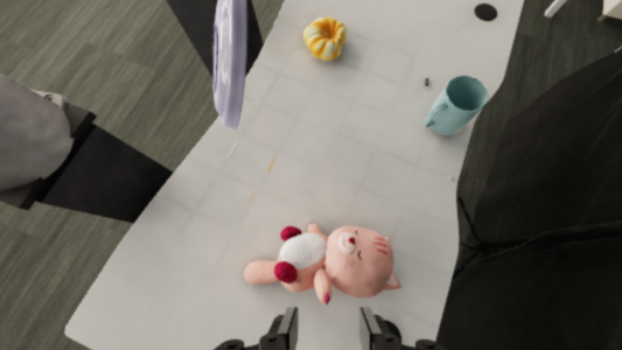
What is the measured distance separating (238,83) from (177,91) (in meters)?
1.36

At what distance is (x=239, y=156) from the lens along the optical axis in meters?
0.54

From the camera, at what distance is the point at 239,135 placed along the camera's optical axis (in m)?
0.55

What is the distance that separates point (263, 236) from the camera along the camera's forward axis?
18.83 inches

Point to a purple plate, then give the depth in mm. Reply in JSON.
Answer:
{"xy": [224, 63], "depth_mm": 310}

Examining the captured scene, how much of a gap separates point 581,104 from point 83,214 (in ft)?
6.70

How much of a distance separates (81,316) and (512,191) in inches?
49.75

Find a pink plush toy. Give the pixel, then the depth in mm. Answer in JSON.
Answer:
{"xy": [300, 270], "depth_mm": 379}

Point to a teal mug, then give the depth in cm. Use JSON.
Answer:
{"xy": [447, 114], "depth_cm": 46.9}

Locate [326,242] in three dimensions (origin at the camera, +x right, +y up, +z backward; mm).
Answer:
(26, -109, -401)

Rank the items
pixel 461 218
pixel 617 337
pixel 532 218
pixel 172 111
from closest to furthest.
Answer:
pixel 617 337 → pixel 532 218 → pixel 461 218 → pixel 172 111

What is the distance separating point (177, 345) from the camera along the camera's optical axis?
42.3 centimetres

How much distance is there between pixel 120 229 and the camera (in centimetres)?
121.2

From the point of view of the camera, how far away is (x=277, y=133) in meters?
0.55

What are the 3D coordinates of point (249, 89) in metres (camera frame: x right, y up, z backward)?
(-0.137, 0.190, -0.594)

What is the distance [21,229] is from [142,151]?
618 millimetres

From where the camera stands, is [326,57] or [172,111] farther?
[172,111]

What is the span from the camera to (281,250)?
40.2cm

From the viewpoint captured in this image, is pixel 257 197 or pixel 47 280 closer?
pixel 257 197

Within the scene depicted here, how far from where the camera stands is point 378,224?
1.554ft
